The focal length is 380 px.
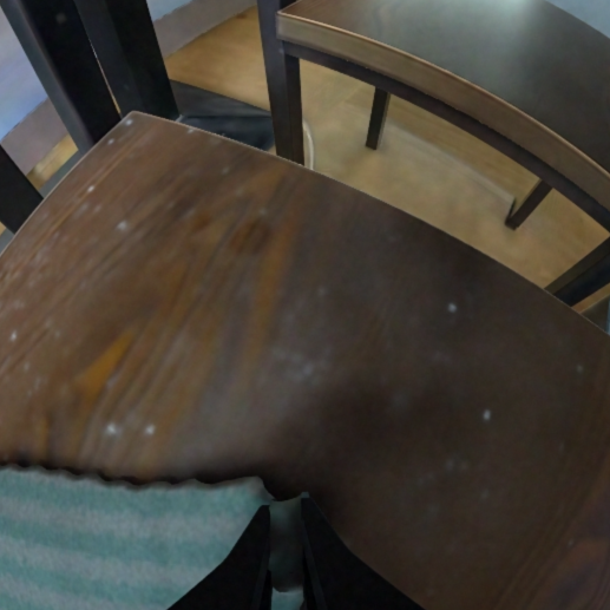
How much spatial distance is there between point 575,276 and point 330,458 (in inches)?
11.98

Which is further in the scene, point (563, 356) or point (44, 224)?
point (44, 224)

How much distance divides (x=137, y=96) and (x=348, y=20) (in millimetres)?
472

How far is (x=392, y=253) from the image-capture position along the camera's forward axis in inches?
5.97

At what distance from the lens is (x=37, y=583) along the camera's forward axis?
0.293 feet

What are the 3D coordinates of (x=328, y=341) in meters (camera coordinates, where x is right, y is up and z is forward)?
(0.009, -0.013, 0.137)

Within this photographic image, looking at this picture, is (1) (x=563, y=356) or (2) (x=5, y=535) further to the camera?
(1) (x=563, y=356)

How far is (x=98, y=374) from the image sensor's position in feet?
0.425

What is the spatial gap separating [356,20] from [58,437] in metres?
0.330

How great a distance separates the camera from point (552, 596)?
0.097m

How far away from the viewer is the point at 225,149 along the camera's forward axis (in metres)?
0.173

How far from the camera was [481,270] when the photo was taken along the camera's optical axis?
15.0 centimetres

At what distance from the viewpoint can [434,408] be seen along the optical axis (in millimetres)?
128

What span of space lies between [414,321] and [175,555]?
0.121m

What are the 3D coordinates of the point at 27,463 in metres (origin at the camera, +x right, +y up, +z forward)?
(-0.112, -0.063, 0.114)

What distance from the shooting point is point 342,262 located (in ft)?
0.490

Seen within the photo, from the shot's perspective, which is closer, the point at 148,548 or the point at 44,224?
the point at 148,548
